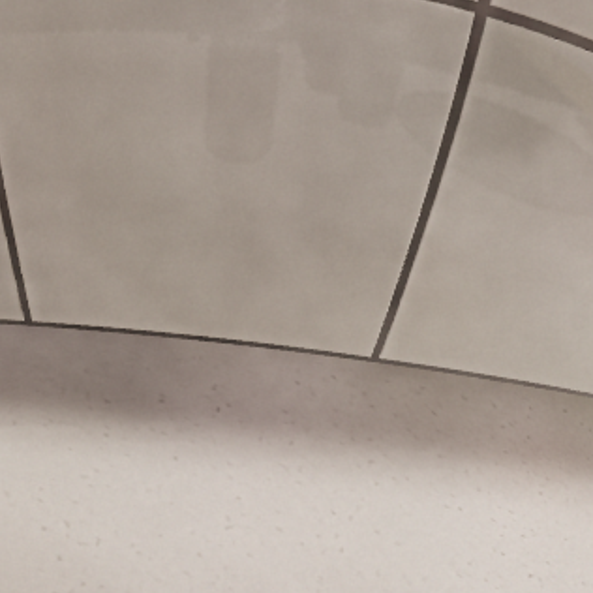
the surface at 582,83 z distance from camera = 0.235 metres
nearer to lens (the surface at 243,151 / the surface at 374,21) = the surface at 374,21
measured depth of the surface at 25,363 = 0.302 metres
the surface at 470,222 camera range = 0.283 metres
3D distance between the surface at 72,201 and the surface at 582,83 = 0.238 metres
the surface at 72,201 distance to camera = 0.272 metres
